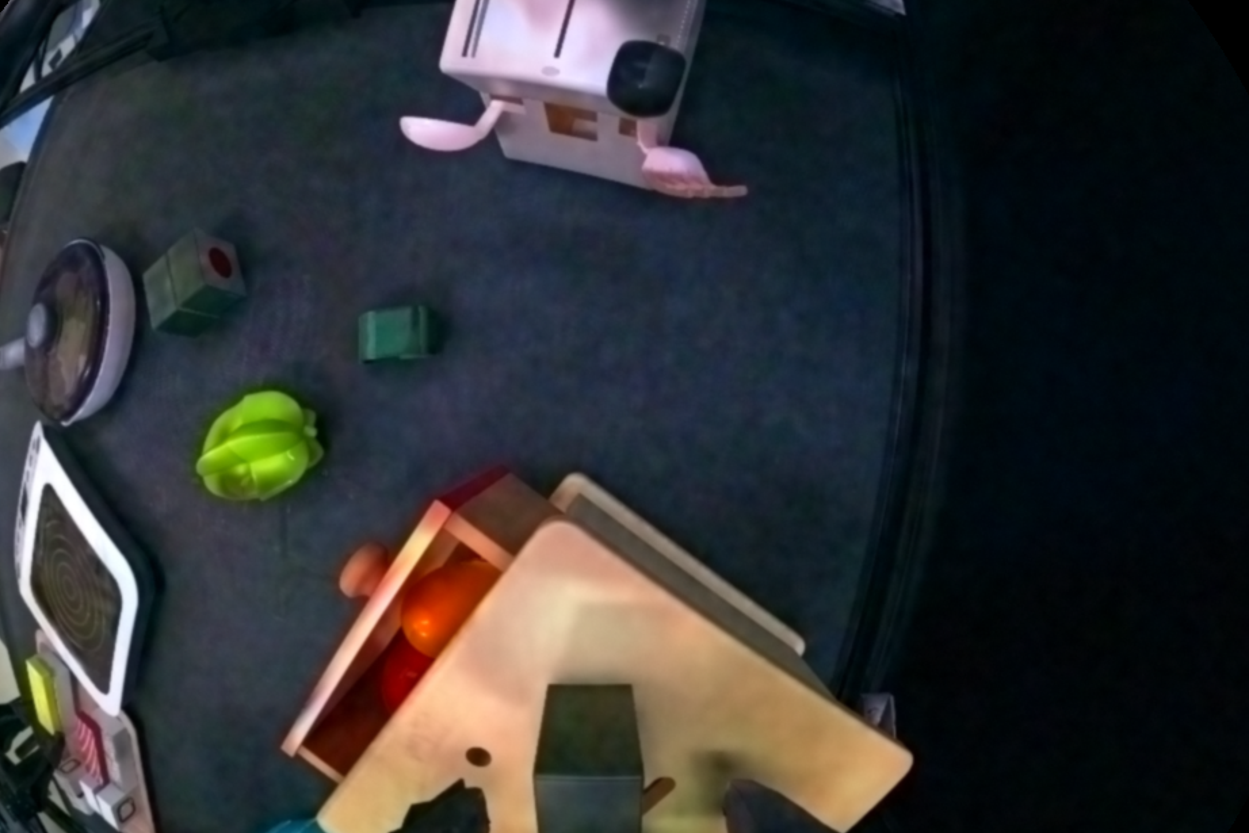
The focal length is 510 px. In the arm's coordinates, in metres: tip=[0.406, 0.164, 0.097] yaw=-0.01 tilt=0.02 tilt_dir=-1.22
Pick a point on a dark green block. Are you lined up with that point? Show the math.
Dark green block: at (202, 268)
Where the gripper would land: (604, 758)
Offset right in the picture ≈ -0.196 m
Offset up in the picture ≈ 0.159 m
Picture right, in the arm's axes = (cos(yaw), sin(yaw)) = (cos(-0.01), sin(-0.01)) = (1.000, -0.010)
Picture up, in the arm's axes = (-sin(yaw), cos(yaw)) = (0.010, 1.000)
Move = offset right · picture right + offset up · picture up = -0.196 · (1.000, -0.010) + 0.159 · (0.010, 1.000) = (-0.194, 0.161) m
Target = tip + move = (0.406, 0.164) + (-0.194, 0.161) = (0.212, 0.325) m
Length of the move = √((-0.194)² + 0.161²) = 0.252 m
Lined up (within 0.02 m)? 0.252 ≥ 0.02, so no
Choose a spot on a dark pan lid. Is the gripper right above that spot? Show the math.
Dark pan lid: at (57, 373)
Where the gripper would land: (604, 758)
Offset right in the picture ≈ -0.330 m
Offset up in the picture ≈ 0.117 m
Picture right, in the arm's axes = (cos(yaw), sin(yaw)) = (cos(-0.01), sin(-0.01)) = (1.000, -0.010)
Picture up, in the arm's axes = (-sin(yaw), cos(yaw)) = (0.010, 1.000)
Move = offset right · picture right + offset up · picture up = -0.330 · (1.000, -0.010) + 0.117 · (0.010, 1.000) = (-0.329, 0.120) m
Target = tip + move = (0.406, 0.164) + (-0.329, 0.120) = (0.077, 0.284) m
Length of the move = √((-0.329)² + 0.120²) = 0.350 m
Lined up (within 0.02 m)? 0.350 ≥ 0.02, so no
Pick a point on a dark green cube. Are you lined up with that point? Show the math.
Dark green cube: at (160, 301)
Where the gripper would land: (604, 758)
Offset right in the picture ≈ -0.225 m
Offset up in the picture ≈ 0.147 m
Picture right, in the arm's axes = (cos(yaw), sin(yaw)) = (cos(-0.01), sin(-0.01)) = (1.000, -0.010)
Picture up, in the arm's axes = (-sin(yaw), cos(yaw)) = (0.010, 1.000)
Move = offset right · picture right + offset up · picture up = -0.225 · (1.000, -0.010) + 0.147 · (0.010, 1.000) = (-0.224, 0.149) m
Target = tip + move = (0.406, 0.164) + (-0.224, 0.149) = (0.182, 0.313) m
Length of the move = √((-0.224)² + 0.149²) = 0.269 m
Lined up (within 0.02 m)? 0.269 ≥ 0.02, so no
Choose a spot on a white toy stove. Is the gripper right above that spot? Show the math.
White toy stove: at (104, 602)
Where the gripper would land: (604, 758)
Offset right in the picture ≈ -0.308 m
Offset up in the picture ≈ -0.026 m (measured parallel to the ground, though from here the point appears above the landing spot)
Picture right, in the arm's axes = (cos(yaw), sin(yaw)) = (cos(-0.01), sin(-0.01)) = (1.000, -0.010)
Picture up, in the arm's axes = (-sin(yaw), cos(yaw)) = (0.010, 1.000)
Move = offset right · picture right + offset up · picture up = -0.308 · (1.000, -0.010) + (-0.026) · (0.010, 1.000) = (-0.308, -0.023) m
Target = tip + move = (0.406, 0.164) + (-0.308, -0.023) = (0.098, 0.141) m
Length of the move = √((-0.308)² + (-0.023)²) = 0.309 m
Lined up (within 0.02 m)? 0.309 ≥ 0.02, so no
